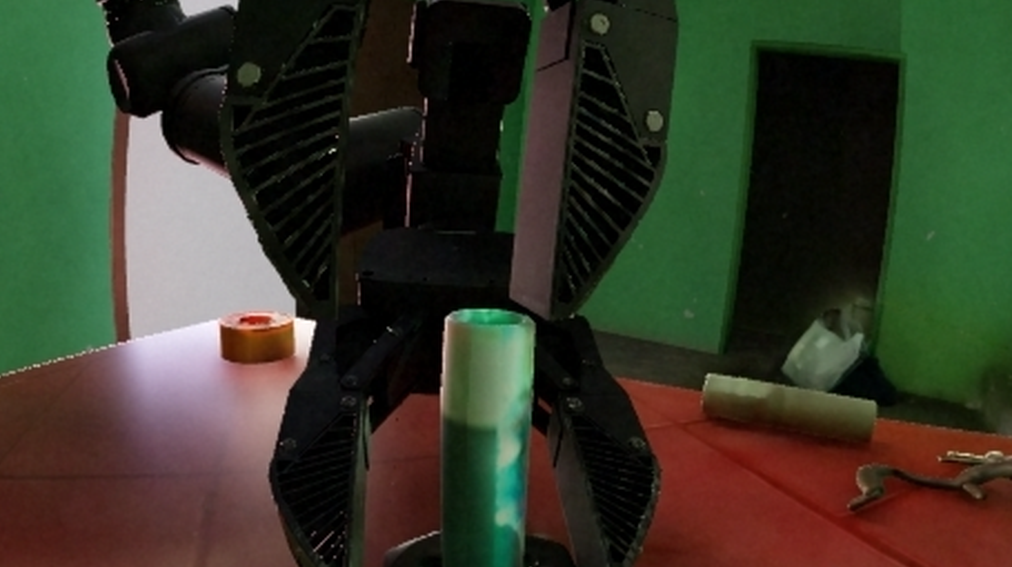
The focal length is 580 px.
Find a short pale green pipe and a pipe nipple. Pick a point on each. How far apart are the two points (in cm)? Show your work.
Short pale green pipe: at (781, 408), depth ≈ 32.1 cm
Pipe nipple: at (483, 552), depth ≈ 12.7 cm
Difference across the image ≈ 13.7 cm
Depth difference = 32.1 - 12.7 = 19.4 cm
Distance = √(difference across the image² + depth difference²) = √(13.7² + 19.4²) = 23.7 cm
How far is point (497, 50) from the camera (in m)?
0.21
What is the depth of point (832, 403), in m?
0.31
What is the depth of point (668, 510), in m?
0.23
